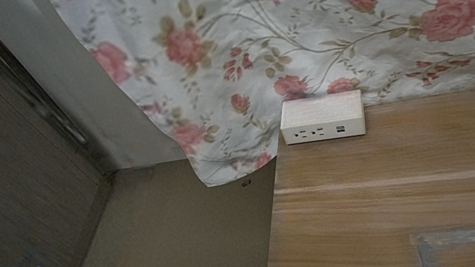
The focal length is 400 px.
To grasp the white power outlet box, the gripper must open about 8.2 cm.
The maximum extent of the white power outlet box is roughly 14.1 cm.
